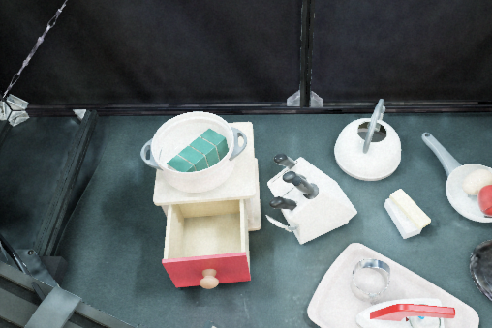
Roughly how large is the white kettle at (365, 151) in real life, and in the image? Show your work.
True span ~ 11.8 cm
Edges: (342, 171), (394, 129)
Span in pixels = sqrt((394 - 342)**2 + (171 - 129)**2) = 67 px
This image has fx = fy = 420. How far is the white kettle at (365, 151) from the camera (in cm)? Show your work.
Distance from the camera = focal length * true span / span in pixels = 420 * 11.8 / 67 = 74.0 cm
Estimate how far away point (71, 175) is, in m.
0.74
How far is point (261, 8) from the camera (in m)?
0.70
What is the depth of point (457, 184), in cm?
75.0
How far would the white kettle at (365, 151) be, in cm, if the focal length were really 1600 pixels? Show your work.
Distance from the camera = focal length * true span / span in pixels = 1600 * 11.8 / 67 = 281.8 cm
